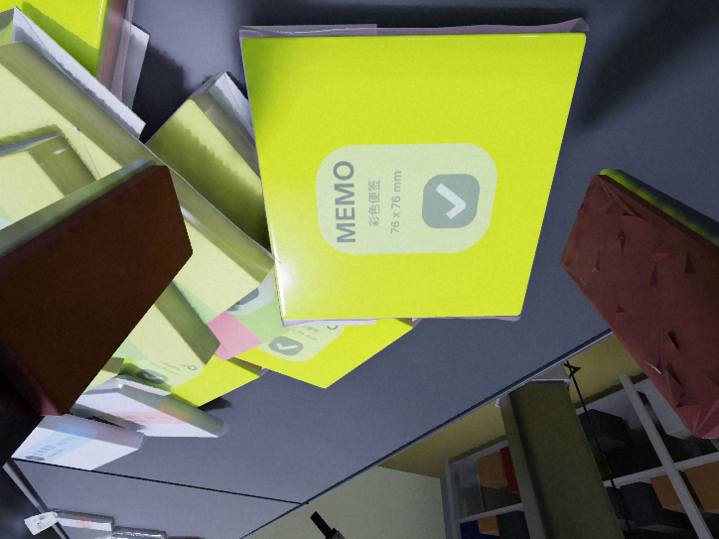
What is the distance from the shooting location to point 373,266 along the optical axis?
10.6cm

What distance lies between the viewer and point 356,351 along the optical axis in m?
0.177

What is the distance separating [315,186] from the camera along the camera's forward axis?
0.310 ft

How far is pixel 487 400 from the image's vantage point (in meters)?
0.239

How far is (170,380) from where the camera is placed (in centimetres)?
20.8

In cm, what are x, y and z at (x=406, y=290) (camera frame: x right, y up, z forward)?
(1.5, -0.6, 11.1)

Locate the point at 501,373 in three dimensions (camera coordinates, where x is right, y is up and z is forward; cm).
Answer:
(8.2, -6.0, 20.7)

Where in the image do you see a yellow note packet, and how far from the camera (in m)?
(344, 121), 0.087 m

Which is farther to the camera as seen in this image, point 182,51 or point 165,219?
point 182,51

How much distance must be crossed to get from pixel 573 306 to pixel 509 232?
8.5 centimetres

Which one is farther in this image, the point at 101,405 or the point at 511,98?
the point at 101,405

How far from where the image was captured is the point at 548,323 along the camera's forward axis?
0.171 meters

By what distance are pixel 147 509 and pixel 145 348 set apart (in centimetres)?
58.1

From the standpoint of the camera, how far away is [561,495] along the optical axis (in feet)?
2.077

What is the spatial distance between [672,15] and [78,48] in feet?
0.463

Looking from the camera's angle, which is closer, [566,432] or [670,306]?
[670,306]

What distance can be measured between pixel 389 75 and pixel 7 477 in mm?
634

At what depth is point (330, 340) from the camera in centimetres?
17.1
